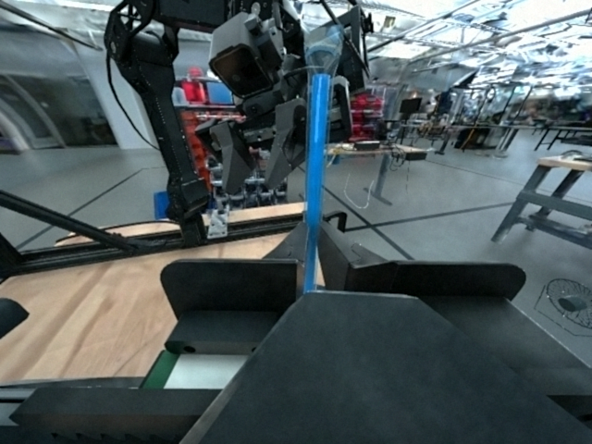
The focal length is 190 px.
(1) what is distance of the blue straw located at (320, 99) to the camera
Give it in inches.
Solution: roughly 3.1 inches
(2) I want to know how far point (216, 154) is from the camera. Give it in inches.
Solution: roughly 9.8 inches
(3) Give the depth of point (221, 267) relative to the camera. Give it in inches.
Solution: roughly 1.5 inches
(4) what is distance of point (14, 436) to the camera
Give it in inches.
Solution: roughly 1.3 inches
(5) Hey, which is nearer the camera, point (150, 97) or point (329, 273)?
Solution: point (329, 273)
(6) Work out how far point (88, 313) is from the camera's viewpoint. Give it in inches.
Solution: roughly 12.8 inches
